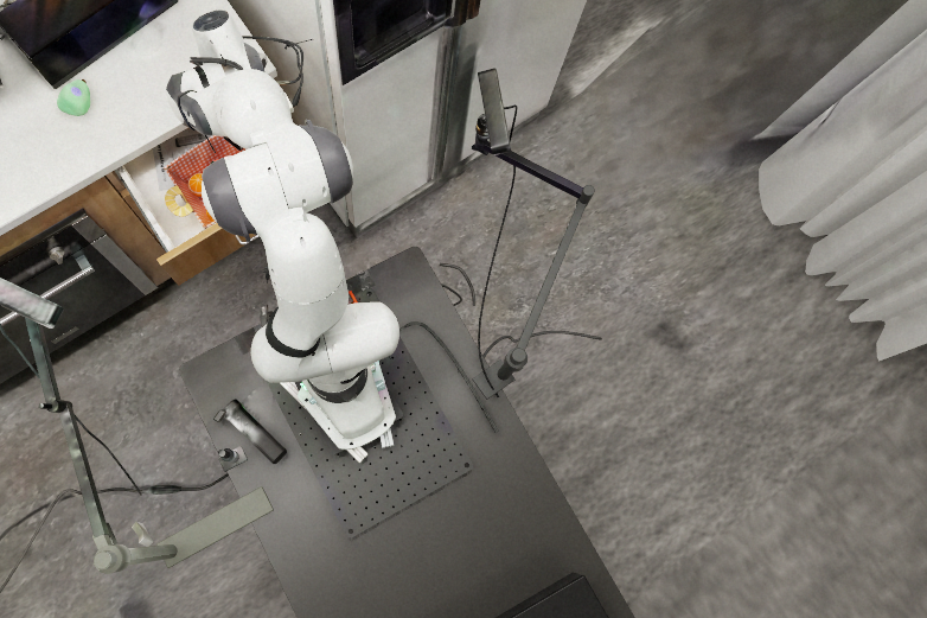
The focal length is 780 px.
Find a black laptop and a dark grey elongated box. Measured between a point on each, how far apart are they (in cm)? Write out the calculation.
Black laptop: at (85, 13), depth ~ 168.4 cm
Dark grey elongated box: at (254, 426), depth ~ 164.3 cm
Gap in the image plane ~ 96.5 cm
Depth gap = 168.4 - 164.3 = 4.1 cm
Straight-line distance = sqrt(gap in the image plane**2 + depth gap**2) = sqrt(96.5**2 + 4.1**2) = 96.6 cm
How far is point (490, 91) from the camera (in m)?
1.51
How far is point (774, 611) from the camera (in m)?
2.31
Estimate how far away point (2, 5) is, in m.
1.79
